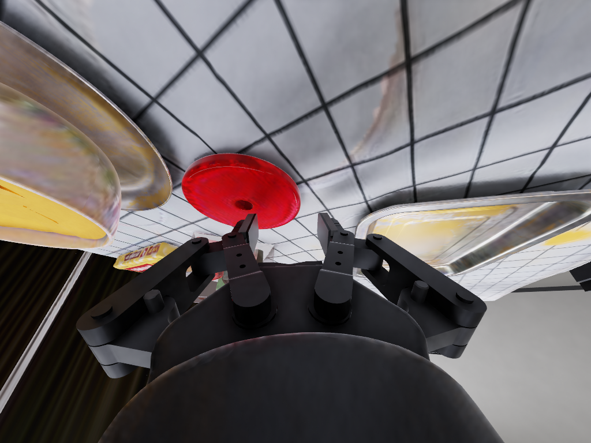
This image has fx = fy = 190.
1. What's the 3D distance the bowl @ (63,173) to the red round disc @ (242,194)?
Roughly 3.5in.
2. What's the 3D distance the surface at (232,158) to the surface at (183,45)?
Roughly 2.2in.
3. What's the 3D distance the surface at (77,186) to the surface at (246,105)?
Roughly 3.5in.
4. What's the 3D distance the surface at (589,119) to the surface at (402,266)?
Roughly 5.4in.
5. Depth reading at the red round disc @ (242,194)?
Roughly 5.8in.
